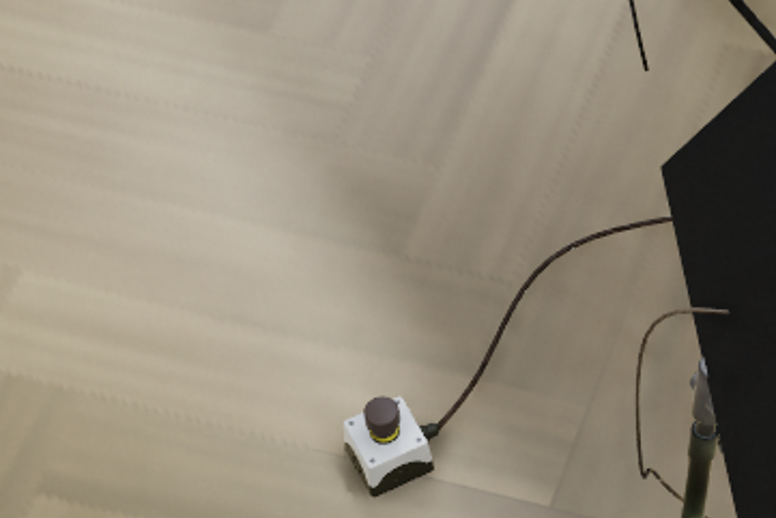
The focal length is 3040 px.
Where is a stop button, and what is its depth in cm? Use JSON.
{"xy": [388, 437], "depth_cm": 340.1}
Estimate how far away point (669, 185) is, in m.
2.487
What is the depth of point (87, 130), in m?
3.767
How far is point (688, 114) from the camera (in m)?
3.780
